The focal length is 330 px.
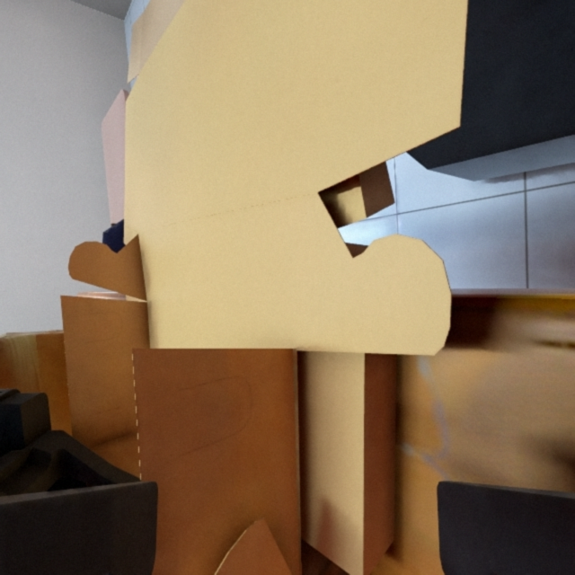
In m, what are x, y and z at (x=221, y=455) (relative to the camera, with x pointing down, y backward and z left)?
(0.050, -0.098, 0.019)

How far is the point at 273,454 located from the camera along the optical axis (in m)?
0.11

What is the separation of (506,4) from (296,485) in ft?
2.31

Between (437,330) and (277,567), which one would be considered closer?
(437,330)

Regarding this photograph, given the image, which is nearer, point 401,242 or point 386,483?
point 401,242

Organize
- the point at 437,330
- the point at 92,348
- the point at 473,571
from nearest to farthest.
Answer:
the point at 473,571 → the point at 437,330 → the point at 92,348

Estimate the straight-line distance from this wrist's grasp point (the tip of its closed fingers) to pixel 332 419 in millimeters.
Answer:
49

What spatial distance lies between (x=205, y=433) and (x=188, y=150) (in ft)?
0.44

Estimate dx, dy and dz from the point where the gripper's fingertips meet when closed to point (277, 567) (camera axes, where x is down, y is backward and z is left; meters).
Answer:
(0.049, -0.049, 0.005)

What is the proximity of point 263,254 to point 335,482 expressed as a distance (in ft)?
0.26

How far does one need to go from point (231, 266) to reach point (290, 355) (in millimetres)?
48

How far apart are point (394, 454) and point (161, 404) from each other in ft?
0.25

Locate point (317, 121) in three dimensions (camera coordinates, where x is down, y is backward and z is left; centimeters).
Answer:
(-4.8, -9.7, -0.9)

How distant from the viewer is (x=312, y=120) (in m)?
0.10

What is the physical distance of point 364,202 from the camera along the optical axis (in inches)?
3.67

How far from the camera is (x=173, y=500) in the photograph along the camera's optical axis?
0.09 meters

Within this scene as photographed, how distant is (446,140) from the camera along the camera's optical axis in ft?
1.92

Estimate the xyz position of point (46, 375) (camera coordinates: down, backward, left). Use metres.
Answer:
(0.108, -0.409, 0.296)

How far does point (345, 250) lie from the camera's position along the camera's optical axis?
3.58 inches

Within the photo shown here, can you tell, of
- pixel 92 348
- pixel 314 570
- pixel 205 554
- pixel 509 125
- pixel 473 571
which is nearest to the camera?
pixel 473 571

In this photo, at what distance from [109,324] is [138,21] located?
0.21 metres

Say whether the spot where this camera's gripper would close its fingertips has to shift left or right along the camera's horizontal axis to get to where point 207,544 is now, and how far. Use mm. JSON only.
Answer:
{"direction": "left", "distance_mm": 25}

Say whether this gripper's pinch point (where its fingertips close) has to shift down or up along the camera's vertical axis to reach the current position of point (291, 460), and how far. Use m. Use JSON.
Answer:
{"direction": "down", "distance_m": 0.018}

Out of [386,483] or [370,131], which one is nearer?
[370,131]

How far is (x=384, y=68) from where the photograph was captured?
0.08 metres

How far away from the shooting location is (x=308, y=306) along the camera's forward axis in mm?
104

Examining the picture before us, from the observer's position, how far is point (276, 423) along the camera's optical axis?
0.11 metres
